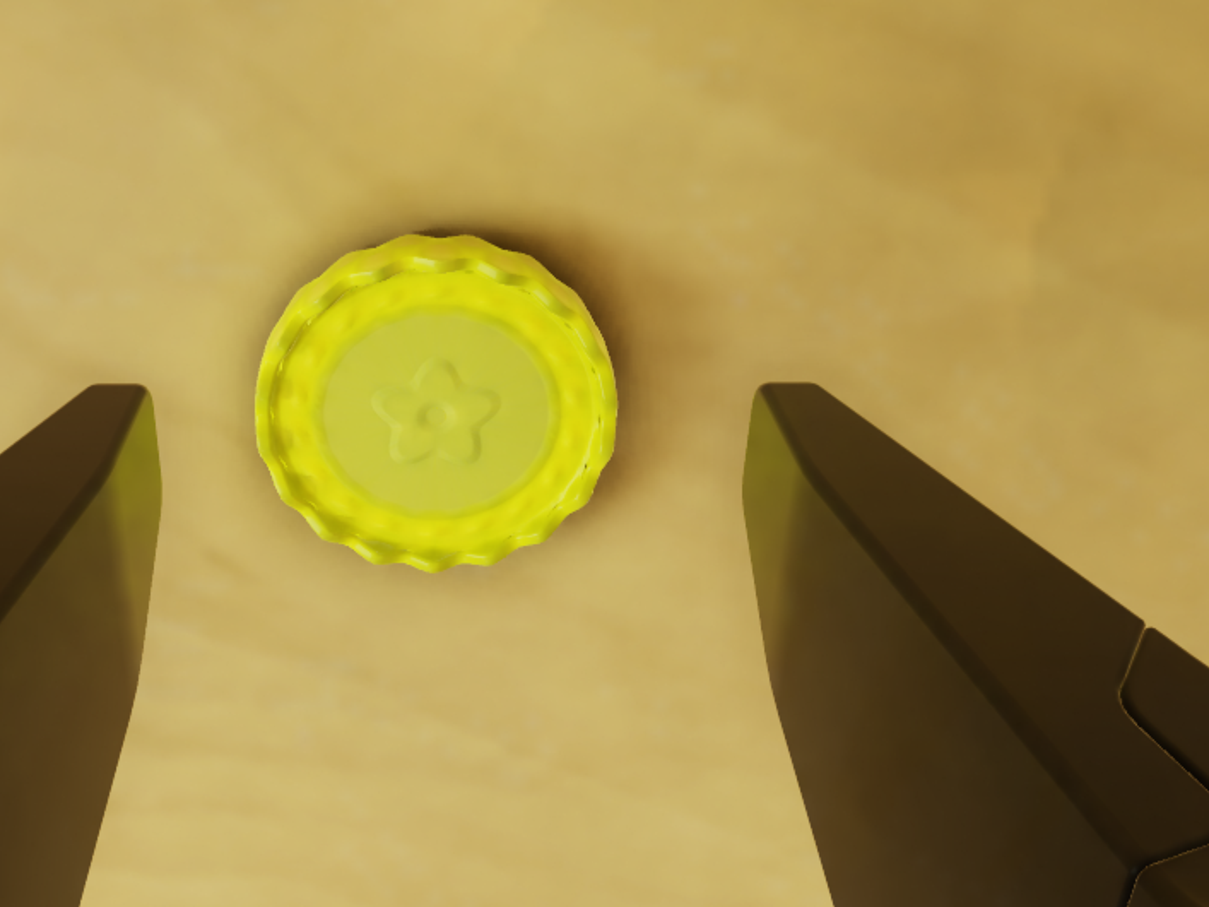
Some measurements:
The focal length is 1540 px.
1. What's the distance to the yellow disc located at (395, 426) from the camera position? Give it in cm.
13.7cm
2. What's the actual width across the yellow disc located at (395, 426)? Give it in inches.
1.2in
